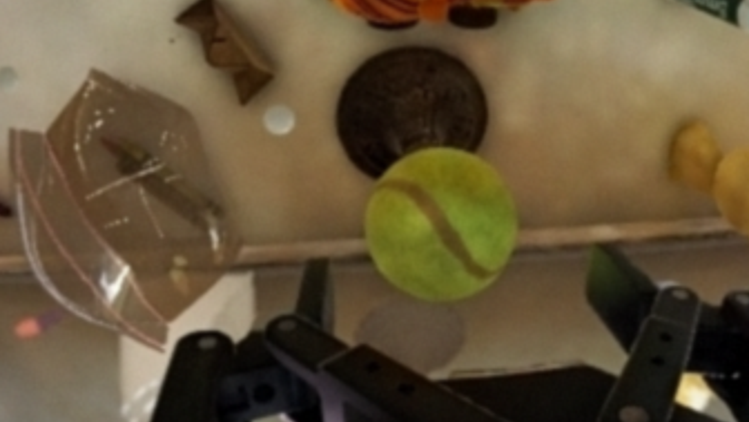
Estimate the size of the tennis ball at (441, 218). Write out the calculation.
Actual span ≈ 6.0 cm
Edge pixels: (441, 147), (441, 300)
Span in pixels = 300 − 147 = 153 px
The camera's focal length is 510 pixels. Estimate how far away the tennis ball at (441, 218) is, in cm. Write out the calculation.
Depth = focal length × actual span / span in pixels = 510 × 6.0 / 153 = 20.0 cm
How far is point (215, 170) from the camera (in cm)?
32.3
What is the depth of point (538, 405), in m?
0.09
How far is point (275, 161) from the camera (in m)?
0.32
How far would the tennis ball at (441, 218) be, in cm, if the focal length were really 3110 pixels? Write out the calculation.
Depth = focal length × actual span / span in pixels = 3110 × 6.0 / 153 = 122.0 cm
